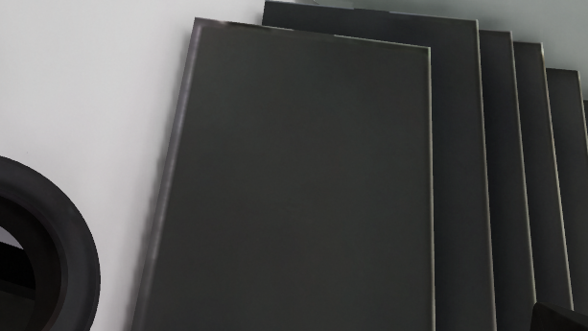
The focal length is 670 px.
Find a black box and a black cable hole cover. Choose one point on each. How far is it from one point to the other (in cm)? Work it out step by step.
Black box: at (264, 304), depth ≈ 20.8 cm
Black cable hole cover: at (60, 316), depth ≈ 19.8 cm
Offset in the image plane ≈ 6.0 cm
Depth offset = 20.8 − 19.8 = 1.0 cm
Distance = √(offset in the image plane² + depth offset²) = √(6.0² + 1.0²) = 6.1 cm
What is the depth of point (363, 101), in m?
0.248
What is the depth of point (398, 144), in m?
0.241
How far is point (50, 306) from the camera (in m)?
0.203
